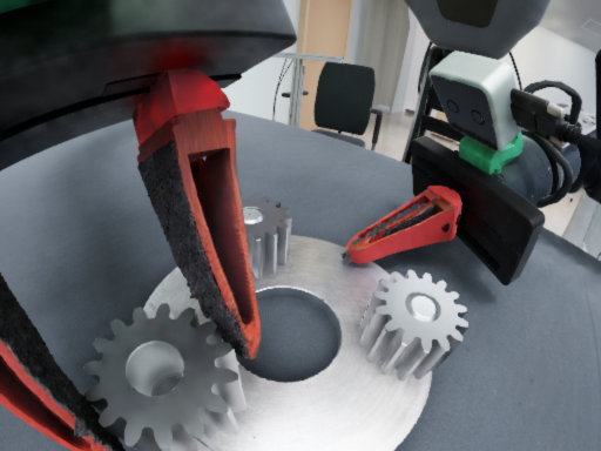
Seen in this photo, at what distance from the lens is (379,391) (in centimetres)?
9.1

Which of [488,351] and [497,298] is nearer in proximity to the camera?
[488,351]

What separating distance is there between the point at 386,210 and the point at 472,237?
8.4 centimetres

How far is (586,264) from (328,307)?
0.965ft

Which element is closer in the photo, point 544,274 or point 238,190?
point 238,190

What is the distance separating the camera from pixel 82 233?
163 mm

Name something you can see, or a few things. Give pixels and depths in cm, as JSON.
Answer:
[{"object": "swivel chair", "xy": [343, 113], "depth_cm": 166.6}, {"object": "silver gear", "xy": [168, 341], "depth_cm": 6.1}]

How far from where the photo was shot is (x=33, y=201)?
0.191 metres

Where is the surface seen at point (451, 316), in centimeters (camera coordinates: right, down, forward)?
(5.9, 3.6, 9.3)

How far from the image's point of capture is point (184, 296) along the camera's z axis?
0.123 meters

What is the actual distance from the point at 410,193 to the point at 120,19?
264 millimetres

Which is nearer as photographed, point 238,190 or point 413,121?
point 238,190

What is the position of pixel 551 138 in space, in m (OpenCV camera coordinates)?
(0.112, -0.039, 0.082)

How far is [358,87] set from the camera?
5.150 feet

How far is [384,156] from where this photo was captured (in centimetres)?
33.2

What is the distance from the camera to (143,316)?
0.215 ft

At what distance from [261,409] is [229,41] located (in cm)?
10.8

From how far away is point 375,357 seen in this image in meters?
0.099
